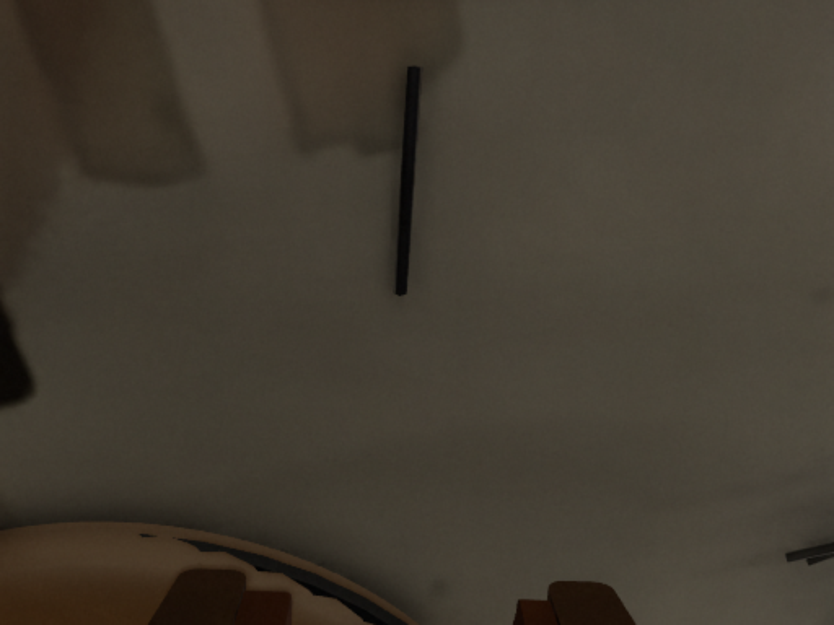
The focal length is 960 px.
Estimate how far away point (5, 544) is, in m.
0.136
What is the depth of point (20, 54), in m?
0.112
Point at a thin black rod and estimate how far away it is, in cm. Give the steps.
Location: (399, 284)
Opposite edges: (398, 295), (415, 65)
Size in pixels = sqrt((415 - 398)^2 + (295 - 65)^2) = 231 px
Physical size ≈ 2.9 cm
Depth = focal length * physical size / size in pixels = 960 * 2.9 / 231 = 12.1 cm
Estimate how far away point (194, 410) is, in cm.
13.3
